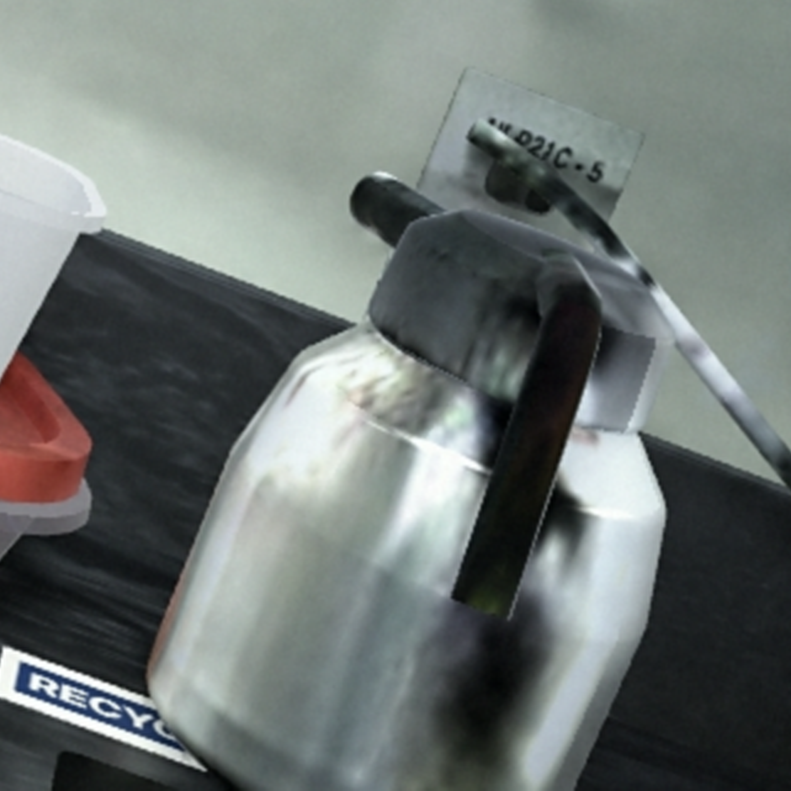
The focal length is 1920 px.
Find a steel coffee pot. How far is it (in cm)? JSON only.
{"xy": [521, 545], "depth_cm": 47.6}
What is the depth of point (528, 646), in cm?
49.8
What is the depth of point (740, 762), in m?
0.711
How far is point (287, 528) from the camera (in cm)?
51.4
